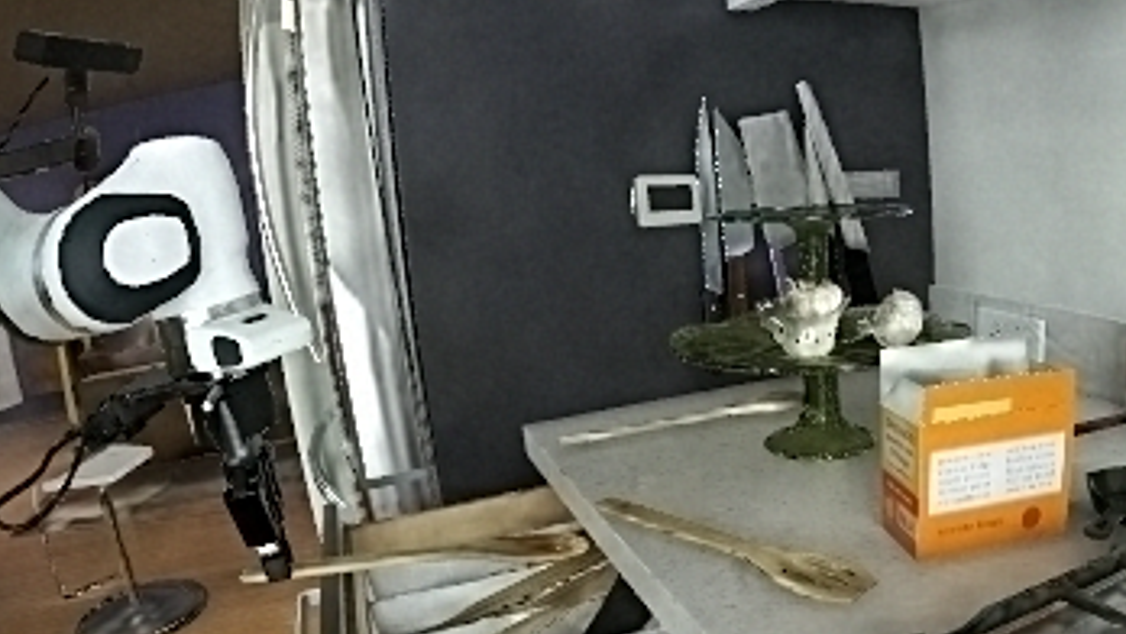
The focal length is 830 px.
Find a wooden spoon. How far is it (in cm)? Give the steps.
Position in the image: (525, 551)
Opposite edges: (291, 564), (588, 544)
Size in the image = √((588 - 291)² + (564 - 544)²) = 298 px
Real size ≈ 25.8 cm
Depth = focal length · real size / size in the image = 830 · 25.8 / 298 = 71.9 cm
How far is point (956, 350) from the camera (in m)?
0.616
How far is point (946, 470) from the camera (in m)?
0.565
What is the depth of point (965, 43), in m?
1.008
